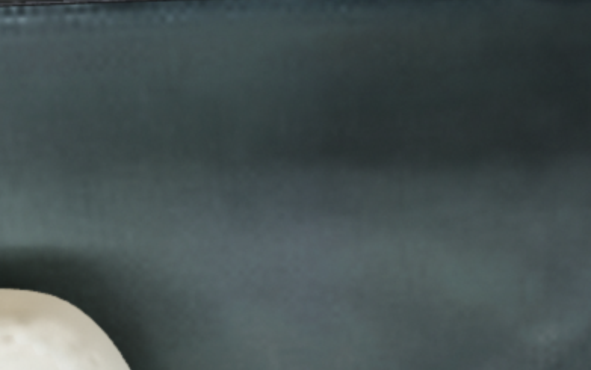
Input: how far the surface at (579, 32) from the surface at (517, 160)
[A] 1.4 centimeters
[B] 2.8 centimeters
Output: B
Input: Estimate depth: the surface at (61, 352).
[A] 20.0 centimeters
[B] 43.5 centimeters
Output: A
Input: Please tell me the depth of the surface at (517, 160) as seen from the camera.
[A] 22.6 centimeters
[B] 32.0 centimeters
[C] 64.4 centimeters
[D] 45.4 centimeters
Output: A
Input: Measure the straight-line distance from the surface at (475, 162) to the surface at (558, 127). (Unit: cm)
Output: 1.8 centimeters
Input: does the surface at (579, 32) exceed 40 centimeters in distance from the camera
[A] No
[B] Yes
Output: A
